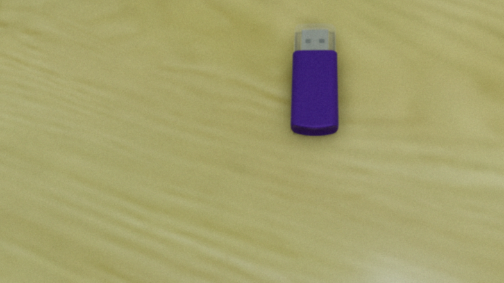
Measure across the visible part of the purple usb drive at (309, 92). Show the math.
Real size ≈ 1.9 cm
Endpoints: (291, 92), (337, 92)
Apparent size = 337 - 291 = 46 px
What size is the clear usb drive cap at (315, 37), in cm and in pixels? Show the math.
Real size ≈ 1.8 cm
Endpoints: (294, 37), (336, 37)
Apparent size = 336 - 294 = 42 px
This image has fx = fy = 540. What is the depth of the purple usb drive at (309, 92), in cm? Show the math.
Distance from the camera = focal length · real size / apparent size = 540 · 1.9 / 46 = 22.3 cm
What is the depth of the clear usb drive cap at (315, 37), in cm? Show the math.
Distance from the camera = focal length · real size / apparent size = 540 · 1.8 / 42 = 23.1 cm
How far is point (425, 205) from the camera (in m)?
0.20
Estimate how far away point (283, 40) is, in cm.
25.1
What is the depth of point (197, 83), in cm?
24.4
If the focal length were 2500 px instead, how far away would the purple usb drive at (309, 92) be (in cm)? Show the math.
Distance from the camera = focal length · real size / apparent size = 2500 · 1.9 / 46 = 103.3 cm
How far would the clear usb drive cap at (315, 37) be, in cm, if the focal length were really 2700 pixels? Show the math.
Distance from the camera = focal length · real size / apparent size = 2700 · 1.8 / 42 = 115.7 cm
